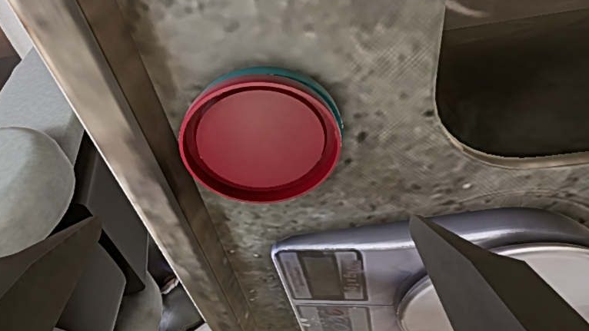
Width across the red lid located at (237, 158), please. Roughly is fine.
Just about 8 centimetres.
